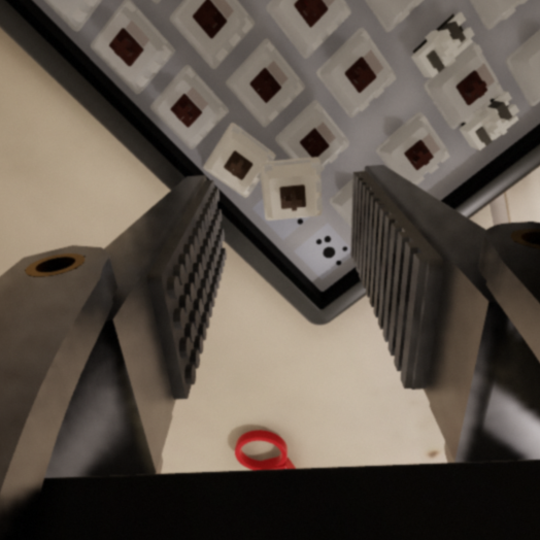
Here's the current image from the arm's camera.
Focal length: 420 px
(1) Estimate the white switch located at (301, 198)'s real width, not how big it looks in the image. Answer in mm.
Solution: 15 millimetres
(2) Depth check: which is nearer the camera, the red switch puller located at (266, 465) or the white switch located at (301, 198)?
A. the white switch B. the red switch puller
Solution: A
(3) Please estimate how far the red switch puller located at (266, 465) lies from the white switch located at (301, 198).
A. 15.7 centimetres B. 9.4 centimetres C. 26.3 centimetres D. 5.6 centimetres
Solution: A
